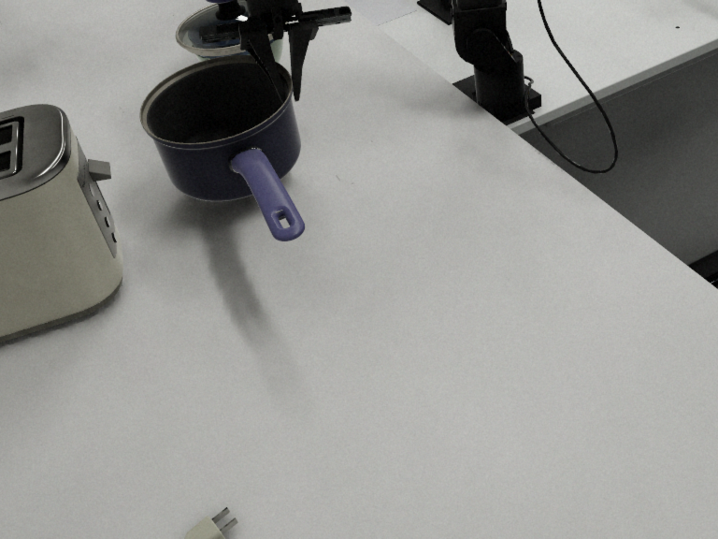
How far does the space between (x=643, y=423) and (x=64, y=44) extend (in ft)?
3.767

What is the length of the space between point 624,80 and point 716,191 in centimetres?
56.6

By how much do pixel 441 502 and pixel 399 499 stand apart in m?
0.034

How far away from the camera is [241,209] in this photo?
99.4 centimetres

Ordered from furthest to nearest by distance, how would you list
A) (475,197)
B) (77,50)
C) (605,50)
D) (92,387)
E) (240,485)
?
(77,50) > (605,50) > (475,197) > (92,387) > (240,485)

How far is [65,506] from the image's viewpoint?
0.721 m

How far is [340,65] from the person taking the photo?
47.68 inches

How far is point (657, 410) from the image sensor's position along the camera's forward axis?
692 millimetres

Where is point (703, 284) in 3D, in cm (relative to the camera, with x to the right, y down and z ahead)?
(32.0, 1.3, 78.6)

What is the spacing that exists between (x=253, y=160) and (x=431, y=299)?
0.734 ft

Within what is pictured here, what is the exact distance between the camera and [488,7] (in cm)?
98.7

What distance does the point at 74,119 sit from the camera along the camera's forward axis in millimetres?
1224

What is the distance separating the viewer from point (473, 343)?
779 millimetres

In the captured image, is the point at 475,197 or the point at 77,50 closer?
the point at 475,197

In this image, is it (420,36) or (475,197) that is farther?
(420,36)

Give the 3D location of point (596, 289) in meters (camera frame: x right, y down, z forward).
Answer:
(0.226, 0.019, 0.803)

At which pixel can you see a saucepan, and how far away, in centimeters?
(241, 113), 105.1 centimeters

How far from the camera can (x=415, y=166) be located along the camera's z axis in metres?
0.999
